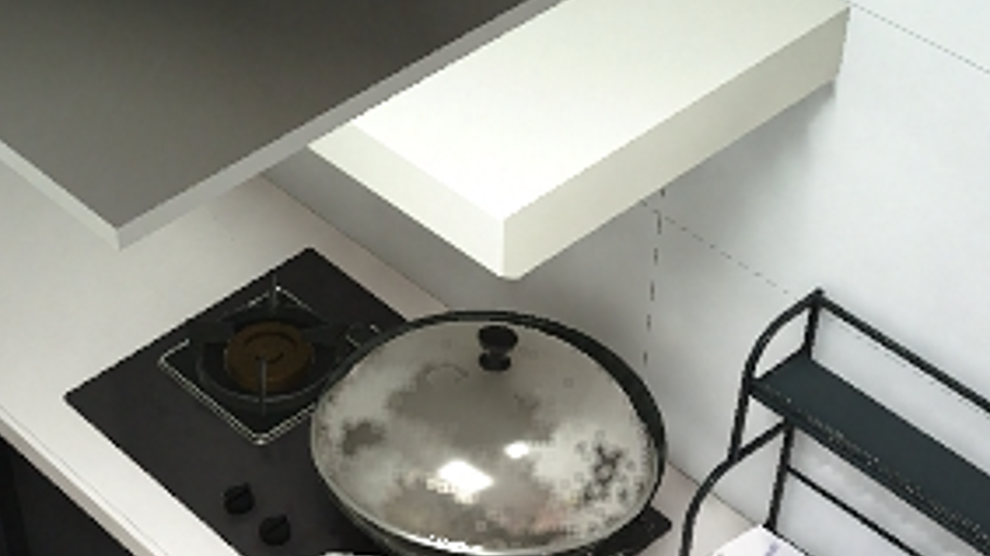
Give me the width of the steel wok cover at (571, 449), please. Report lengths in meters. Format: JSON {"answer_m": 0.28}
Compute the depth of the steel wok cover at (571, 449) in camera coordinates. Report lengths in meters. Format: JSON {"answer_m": 2.39}
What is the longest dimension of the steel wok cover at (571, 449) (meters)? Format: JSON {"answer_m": 0.40}
